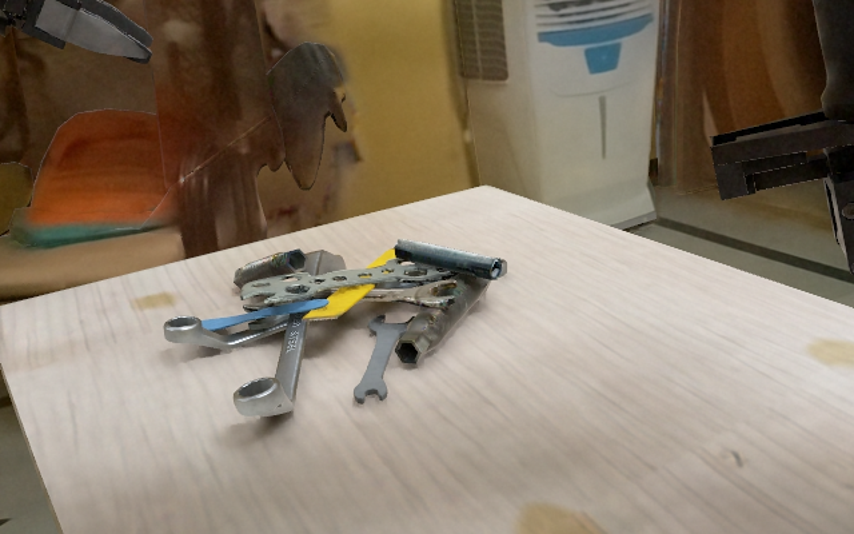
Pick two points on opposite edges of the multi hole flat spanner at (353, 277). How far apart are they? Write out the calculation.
Real span ≈ 12.6 cm
Edges: (240, 293), (432, 267)
Span in pixels = √((432 - 240)² + (293 - 267)²) = 194 px
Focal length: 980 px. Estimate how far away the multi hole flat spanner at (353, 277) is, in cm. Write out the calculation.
Distance from the camera = focal length × real span / span in pixels = 980 × 12.6 / 194 = 63.6 cm
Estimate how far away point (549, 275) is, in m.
0.682
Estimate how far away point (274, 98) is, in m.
1.972
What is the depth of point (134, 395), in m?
0.566
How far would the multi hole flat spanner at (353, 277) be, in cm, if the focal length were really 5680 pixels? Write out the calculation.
Distance from the camera = focal length × real span / span in pixels = 5680 × 12.6 / 194 = 368.9 cm
